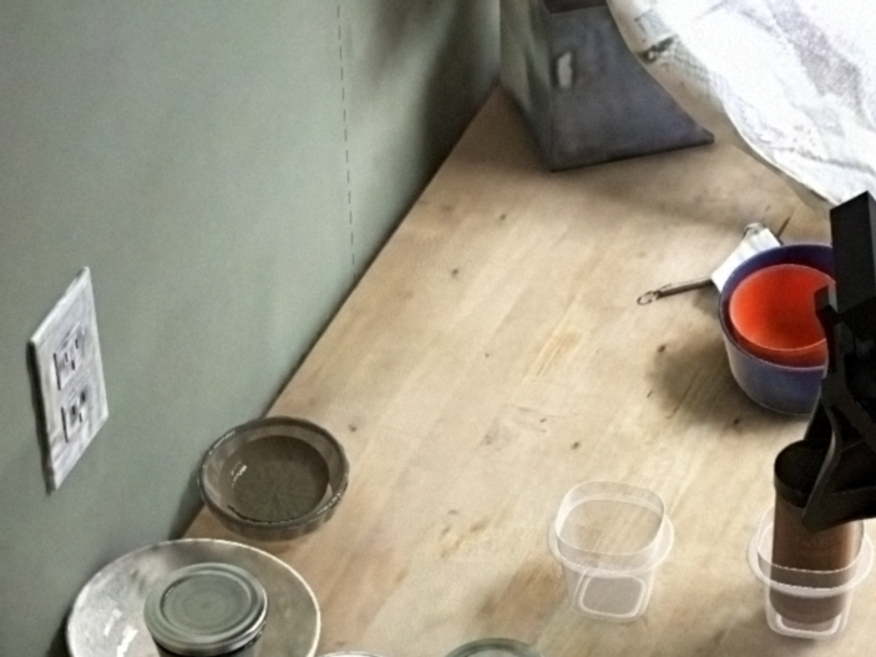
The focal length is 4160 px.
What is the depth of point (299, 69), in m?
2.552
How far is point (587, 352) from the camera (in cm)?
265.2
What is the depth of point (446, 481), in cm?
256.2
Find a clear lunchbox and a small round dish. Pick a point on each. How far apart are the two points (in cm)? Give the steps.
Clear lunchbox: pixel (618, 545), depth ≈ 249.1 cm
Small round dish: pixel (285, 489), depth ≈ 254.7 cm
Gap across the image ≈ 20.7 cm
Depth gap = 254.7 - 249.1 = 5.6 cm
Distance = √(gap across the image² + depth gap²) = √(20.7² + 5.6²) = 21.4 cm
